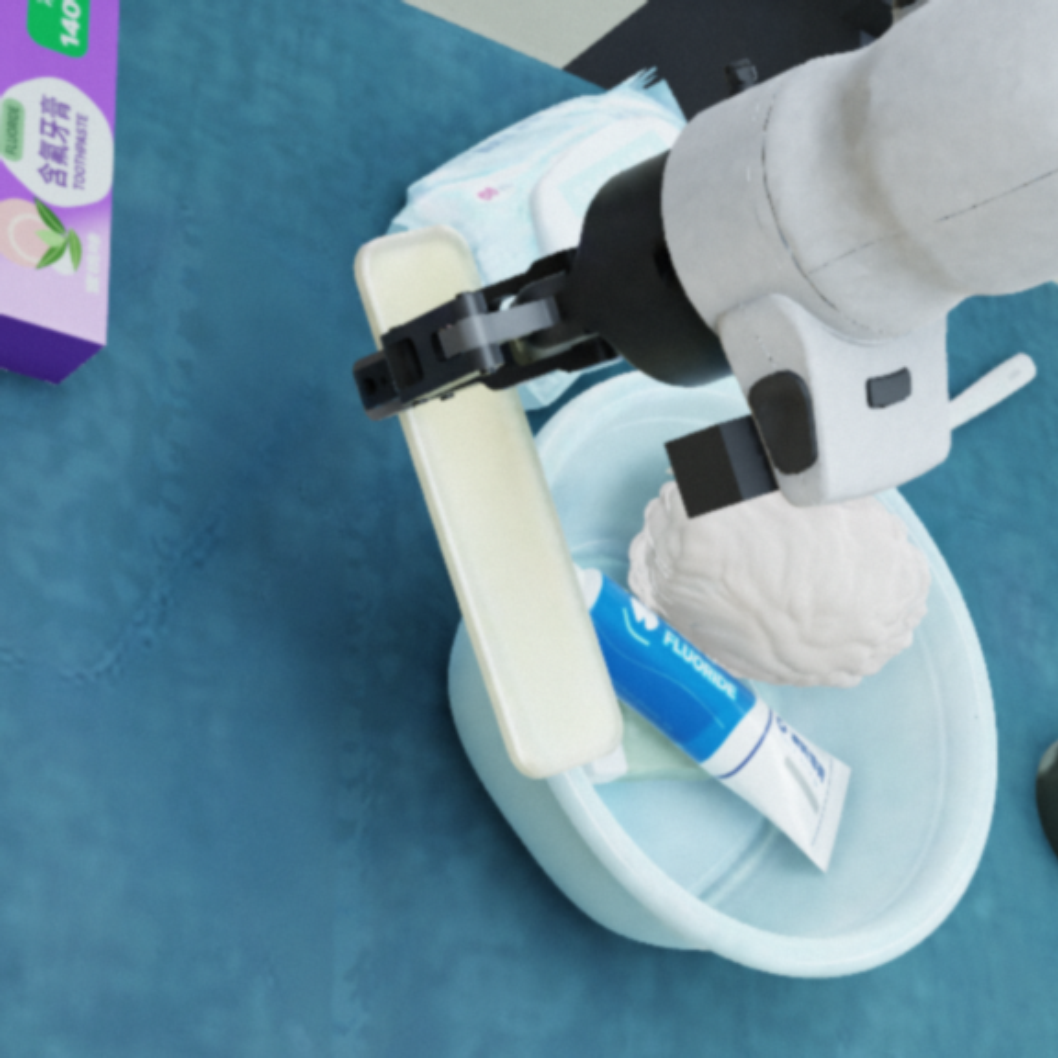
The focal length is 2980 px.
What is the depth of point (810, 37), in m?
1.588
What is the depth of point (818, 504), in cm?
91.2
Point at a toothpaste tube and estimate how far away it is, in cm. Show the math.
Location: (754, 746)
Endpoints: (681, 749), (738, 681)
Size in pixels = √((738 − 681)² + (749 − 681)²) = 89 px
Real size ≈ 3.6 cm
Depth = focal length × real size ÷ size in pixels = 2980 × 3.6 ÷ 89 = 120.5 cm
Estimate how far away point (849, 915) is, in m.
1.212
